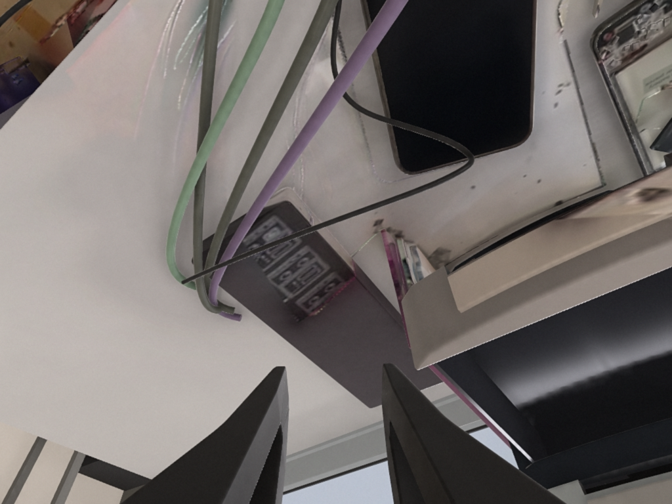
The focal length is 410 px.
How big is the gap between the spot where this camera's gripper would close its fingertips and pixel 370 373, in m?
0.27

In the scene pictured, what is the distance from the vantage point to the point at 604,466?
0.591 feet

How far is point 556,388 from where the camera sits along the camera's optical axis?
8.81 inches

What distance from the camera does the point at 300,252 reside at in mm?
272

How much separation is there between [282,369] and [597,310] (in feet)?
0.50

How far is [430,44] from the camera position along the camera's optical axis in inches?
7.92

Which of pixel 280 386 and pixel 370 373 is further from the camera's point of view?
pixel 370 373

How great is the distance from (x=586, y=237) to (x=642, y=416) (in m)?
0.17

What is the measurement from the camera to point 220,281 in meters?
0.29

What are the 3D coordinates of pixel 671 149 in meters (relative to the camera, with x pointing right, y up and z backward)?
(0.196, 0.060, -0.237)

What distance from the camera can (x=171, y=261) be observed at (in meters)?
0.28

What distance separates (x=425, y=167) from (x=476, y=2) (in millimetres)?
86

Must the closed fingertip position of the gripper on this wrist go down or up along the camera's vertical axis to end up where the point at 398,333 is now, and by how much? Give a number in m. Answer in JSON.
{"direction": "down", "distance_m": 0.030}

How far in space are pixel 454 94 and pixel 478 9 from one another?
0.129ft

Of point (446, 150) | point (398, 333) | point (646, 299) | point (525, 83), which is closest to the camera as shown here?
point (646, 299)

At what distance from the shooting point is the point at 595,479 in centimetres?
18.4

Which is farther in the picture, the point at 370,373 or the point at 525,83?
the point at 370,373

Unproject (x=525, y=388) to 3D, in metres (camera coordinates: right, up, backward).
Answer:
(0.104, -0.075, -0.223)

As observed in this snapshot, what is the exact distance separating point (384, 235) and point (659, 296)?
0.501 feet

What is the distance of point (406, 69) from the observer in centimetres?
20.8

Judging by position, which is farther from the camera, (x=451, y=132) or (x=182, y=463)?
(x=451, y=132)

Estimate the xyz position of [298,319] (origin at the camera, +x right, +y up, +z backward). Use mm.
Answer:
(-29, -53, -315)

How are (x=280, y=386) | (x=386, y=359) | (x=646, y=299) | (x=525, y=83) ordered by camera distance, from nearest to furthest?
(x=280, y=386), (x=646, y=299), (x=525, y=83), (x=386, y=359)

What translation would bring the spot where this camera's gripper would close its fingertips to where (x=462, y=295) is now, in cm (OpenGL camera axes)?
(4.5, 2.1, -3.2)

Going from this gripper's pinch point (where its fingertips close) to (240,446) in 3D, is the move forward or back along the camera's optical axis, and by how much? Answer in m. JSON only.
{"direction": "back", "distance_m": 0.045}

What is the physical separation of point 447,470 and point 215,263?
238mm

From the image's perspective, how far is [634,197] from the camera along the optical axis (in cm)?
12.7
